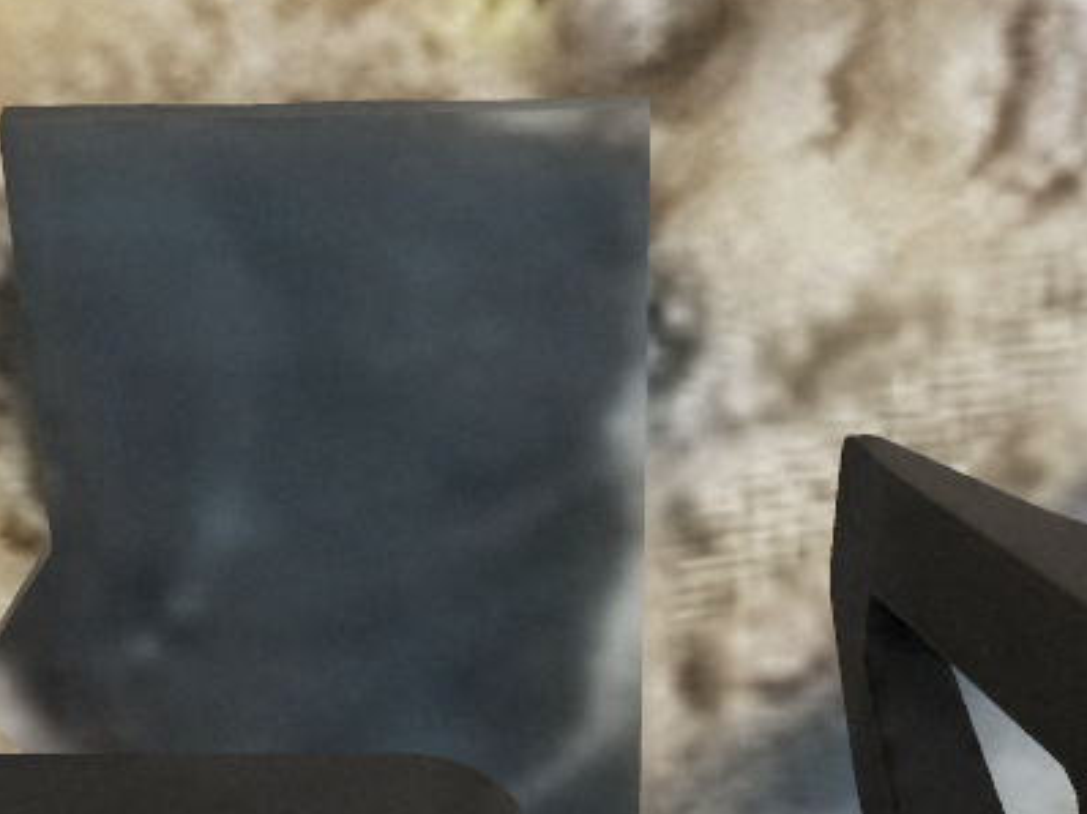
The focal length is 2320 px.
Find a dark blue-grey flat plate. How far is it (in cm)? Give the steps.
Location: (263, 539)
Opposite edges: (41, 459), (644, 467)
Size in pixels = √((644 - 41)² + (467 - 459)²) = 603 px
Actual size ≈ 5.0 cm
Distance from the camera = focal length · actual size / size in pixels = 2320 · 5.0 / 603 = 19.2 cm
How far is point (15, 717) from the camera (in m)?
0.20
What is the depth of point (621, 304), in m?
0.18
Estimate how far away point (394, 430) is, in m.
0.19
